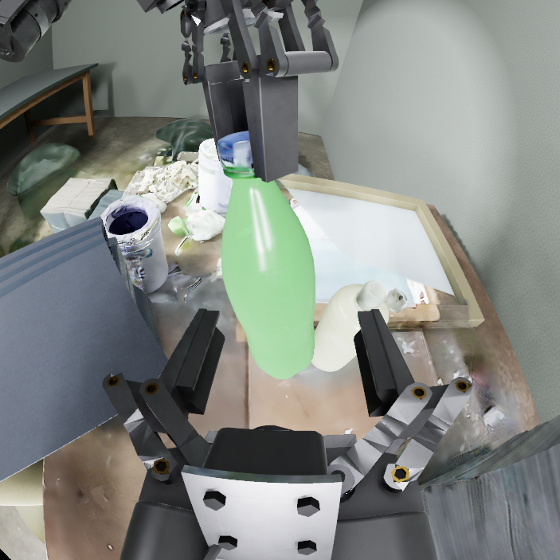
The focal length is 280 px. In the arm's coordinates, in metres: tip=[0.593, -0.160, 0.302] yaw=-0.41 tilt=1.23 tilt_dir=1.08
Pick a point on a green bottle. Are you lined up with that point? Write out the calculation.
Green bottle: at (268, 256)
Spot straight below the gripper: (251, 413)
Offset right in the image ≈ -0.015 m (measured parallel to the ground, though from here the point appears right of the landing spot)
Offset up in the image ≈ 0.033 m
Image right, in the arm's axes = (cos(yaw), sin(yaw)) = (cos(-0.41), sin(-0.41)) = (0.917, -0.399)
Image up, in the arm's axes = (-sin(yaw), cos(yaw)) = (0.399, 0.917)
Move = offset right × image right + offset up × image up = -0.015 × (0.917, -0.399) + 0.033 × (0.399, 0.917) = (-0.001, 0.036) m
Target = tip + move = (0.593, -0.160) + (-0.001, 0.036) = (0.592, -0.124) m
Length of the move = √((-0.001)² + 0.036²) = 0.036 m
Lined up (within 0.02 m)? 0.036 ≥ 0.02, so no
